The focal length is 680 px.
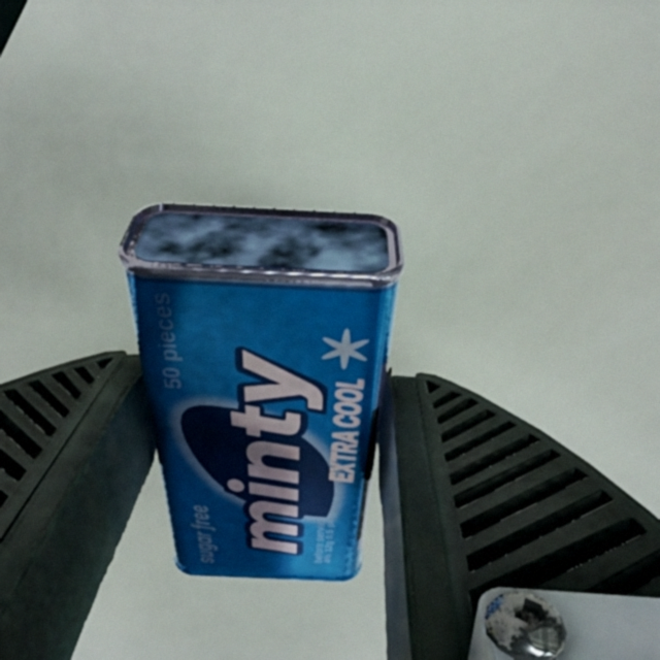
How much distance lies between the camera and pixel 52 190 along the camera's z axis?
18.5cm

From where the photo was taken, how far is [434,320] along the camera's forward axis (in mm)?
216

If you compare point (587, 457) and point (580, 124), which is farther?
point (587, 457)

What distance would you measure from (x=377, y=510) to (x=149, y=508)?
3.67 inches

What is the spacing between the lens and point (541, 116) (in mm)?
174

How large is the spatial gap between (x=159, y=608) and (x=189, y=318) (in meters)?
0.273

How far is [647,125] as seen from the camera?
0.577 ft

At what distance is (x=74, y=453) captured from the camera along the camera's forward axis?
0.093m

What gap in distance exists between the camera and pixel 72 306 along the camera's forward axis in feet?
0.689

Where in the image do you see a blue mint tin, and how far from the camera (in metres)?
(230,391), 0.106 metres

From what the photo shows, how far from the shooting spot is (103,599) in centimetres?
31.9

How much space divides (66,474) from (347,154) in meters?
0.118

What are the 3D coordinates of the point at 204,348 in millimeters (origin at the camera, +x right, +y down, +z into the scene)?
(-19, 3, 100)

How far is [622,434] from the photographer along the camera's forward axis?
25.2cm

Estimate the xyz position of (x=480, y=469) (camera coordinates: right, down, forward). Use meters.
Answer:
(0.022, 0.020, 0.098)

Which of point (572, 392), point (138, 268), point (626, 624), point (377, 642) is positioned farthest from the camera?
point (377, 642)

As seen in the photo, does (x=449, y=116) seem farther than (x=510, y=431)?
Yes

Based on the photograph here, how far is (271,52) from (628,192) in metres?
0.104
